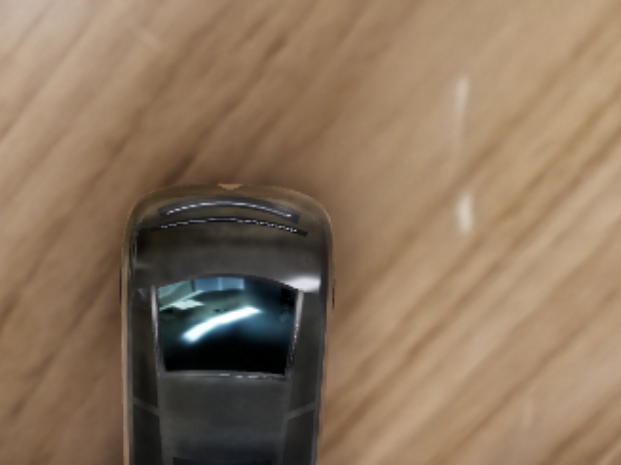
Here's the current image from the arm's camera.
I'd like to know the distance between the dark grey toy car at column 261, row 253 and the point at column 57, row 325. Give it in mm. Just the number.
39
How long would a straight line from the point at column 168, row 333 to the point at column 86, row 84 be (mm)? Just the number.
38
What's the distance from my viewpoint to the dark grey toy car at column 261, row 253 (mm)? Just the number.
143
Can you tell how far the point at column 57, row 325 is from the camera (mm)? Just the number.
159
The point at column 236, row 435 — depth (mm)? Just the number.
144
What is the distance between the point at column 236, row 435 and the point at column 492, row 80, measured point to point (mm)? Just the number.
63
